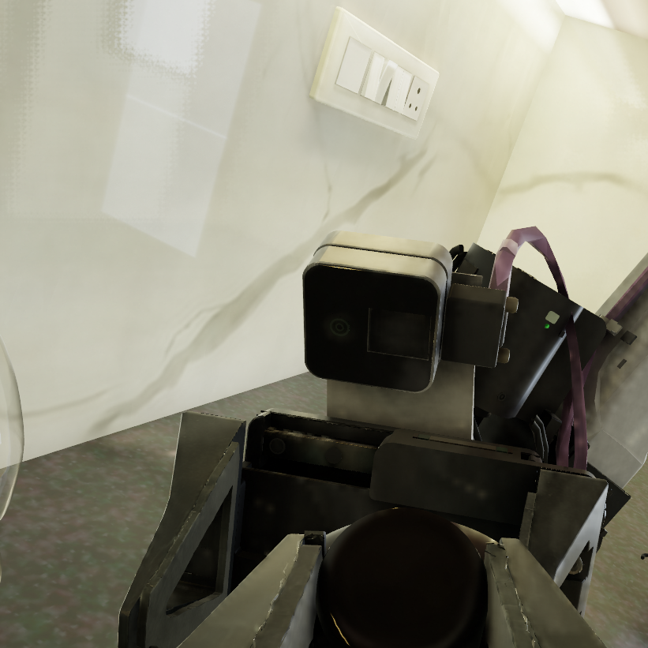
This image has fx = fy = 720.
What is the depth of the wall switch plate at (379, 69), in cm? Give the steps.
Actual span ~ 8.6 cm
Opposite edges: (358, 117), (389, 39)
Span in the image = sqrt((389 - 358)**2 + (117 - 39)**2) = 84 px
Depth = focal length * actual span / span in the image = 720 * 8.6 / 84 = 73.7 cm
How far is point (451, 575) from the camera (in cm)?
8.9
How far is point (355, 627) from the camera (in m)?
0.085
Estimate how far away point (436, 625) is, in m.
0.085
